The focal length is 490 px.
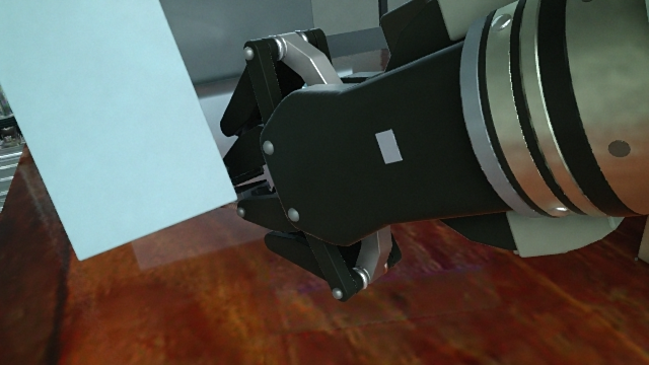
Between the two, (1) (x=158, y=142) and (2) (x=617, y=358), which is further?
(2) (x=617, y=358)

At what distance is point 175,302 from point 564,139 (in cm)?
28.6

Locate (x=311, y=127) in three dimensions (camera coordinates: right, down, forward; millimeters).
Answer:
(-5, -22, 190)

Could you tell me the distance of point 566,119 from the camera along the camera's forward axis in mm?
112

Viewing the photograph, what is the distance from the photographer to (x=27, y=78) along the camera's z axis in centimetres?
20.6

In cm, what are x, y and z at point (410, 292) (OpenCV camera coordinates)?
(5.6, 7.2, 32.0)

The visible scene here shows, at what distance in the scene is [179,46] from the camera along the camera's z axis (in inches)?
31.04

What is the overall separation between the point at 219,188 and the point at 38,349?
186 millimetres

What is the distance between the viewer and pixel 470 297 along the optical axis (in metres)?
0.31

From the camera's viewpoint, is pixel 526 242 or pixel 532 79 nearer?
pixel 532 79

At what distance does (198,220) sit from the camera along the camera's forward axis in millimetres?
428

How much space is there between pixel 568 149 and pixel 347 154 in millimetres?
82

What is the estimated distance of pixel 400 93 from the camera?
15.6cm

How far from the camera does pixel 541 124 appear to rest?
117 millimetres

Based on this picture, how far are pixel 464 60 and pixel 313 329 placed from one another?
0.693 ft

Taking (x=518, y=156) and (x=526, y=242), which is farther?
(x=526, y=242)

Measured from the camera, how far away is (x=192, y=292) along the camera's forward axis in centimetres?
34.2

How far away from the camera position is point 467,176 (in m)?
0.15

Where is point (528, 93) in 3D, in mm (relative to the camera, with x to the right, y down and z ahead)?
(49, -21, 118)

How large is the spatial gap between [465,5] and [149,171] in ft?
0.49

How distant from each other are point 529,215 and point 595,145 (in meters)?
0.04

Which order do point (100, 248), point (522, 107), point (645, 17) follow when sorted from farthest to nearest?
point (100, 248) → point (522, 107) → point (645, 17)

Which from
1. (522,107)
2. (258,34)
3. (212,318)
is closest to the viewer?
(522,107)
